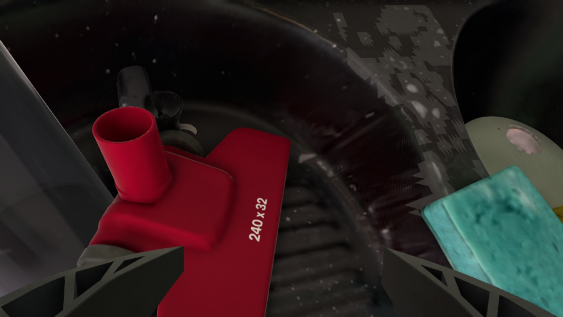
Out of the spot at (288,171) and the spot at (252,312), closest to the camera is the spot at (252,312).
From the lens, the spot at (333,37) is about 31.7 centimeters away.
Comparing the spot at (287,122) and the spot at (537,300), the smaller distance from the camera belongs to the spot at (537,300).
